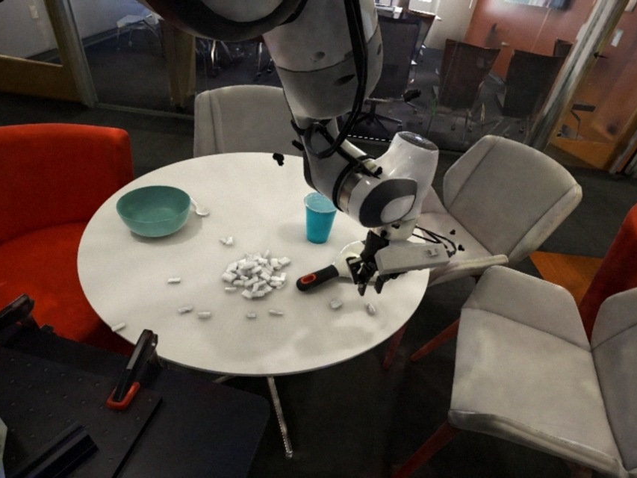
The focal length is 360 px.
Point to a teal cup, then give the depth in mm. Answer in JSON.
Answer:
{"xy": [320, 204], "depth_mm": 985}

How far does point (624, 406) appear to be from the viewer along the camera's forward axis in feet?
3.173

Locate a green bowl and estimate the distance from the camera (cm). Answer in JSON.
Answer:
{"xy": [152, 203], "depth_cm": 100.2}

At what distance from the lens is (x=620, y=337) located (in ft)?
3.569

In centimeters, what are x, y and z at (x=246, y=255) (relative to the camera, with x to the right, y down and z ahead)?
(-17.4, 3.9, 89.3)

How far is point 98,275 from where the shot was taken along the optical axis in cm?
81.1

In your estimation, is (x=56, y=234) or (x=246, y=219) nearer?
(x=246, y=219)

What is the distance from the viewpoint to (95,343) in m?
1.119

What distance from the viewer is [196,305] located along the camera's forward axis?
0.776 m

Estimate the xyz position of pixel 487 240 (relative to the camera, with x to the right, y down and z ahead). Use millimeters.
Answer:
(736, 5, 1549)

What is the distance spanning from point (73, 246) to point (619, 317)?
71.96 inches

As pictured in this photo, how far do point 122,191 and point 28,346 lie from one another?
62.0 centimetres

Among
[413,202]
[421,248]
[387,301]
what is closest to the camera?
[413,202]

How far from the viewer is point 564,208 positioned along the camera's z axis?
1.269m

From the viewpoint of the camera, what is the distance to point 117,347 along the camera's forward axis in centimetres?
124.2

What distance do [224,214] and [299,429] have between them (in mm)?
837

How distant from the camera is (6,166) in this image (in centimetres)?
124.2

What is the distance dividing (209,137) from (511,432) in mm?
1524

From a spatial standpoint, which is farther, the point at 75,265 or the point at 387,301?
the point at 75,265
